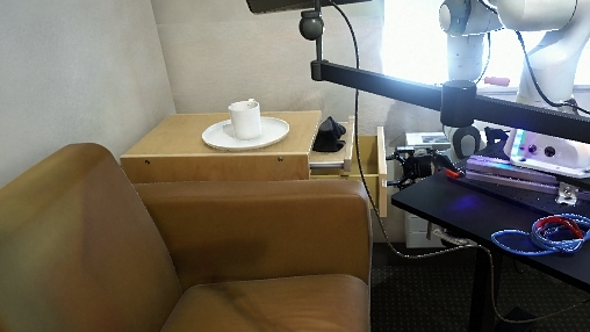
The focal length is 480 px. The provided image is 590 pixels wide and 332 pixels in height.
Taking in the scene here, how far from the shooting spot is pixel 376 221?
1987mm

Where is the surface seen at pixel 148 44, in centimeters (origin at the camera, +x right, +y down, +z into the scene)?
(-49.5, -41.1, 172.9)

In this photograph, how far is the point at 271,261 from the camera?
129.3 cm

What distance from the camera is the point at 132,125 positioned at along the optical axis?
160.0 cm

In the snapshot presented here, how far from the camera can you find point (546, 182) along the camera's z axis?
99.1 cm

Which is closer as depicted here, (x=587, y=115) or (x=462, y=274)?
(x=587, y=115)

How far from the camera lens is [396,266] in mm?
2059

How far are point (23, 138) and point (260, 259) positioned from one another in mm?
614

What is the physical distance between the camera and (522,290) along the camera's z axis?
1825 millimetres

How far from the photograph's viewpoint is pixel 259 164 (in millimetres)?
1398

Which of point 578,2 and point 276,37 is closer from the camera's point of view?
point 578,2

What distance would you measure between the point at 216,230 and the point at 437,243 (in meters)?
0.965

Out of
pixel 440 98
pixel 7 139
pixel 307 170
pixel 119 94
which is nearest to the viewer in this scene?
pixel 440 98

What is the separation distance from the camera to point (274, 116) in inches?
66.88

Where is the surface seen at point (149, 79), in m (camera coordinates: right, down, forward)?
(-0.493, -0.293, 1.724)

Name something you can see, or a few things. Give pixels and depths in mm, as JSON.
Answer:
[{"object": "white plate", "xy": [273, 135], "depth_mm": 1517}, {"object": "white cup", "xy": [243, 113], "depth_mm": 1451}, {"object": "black sock", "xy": [329, 132], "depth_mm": 1451}]

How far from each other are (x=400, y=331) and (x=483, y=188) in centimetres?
86.0

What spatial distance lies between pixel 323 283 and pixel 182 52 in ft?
3.415
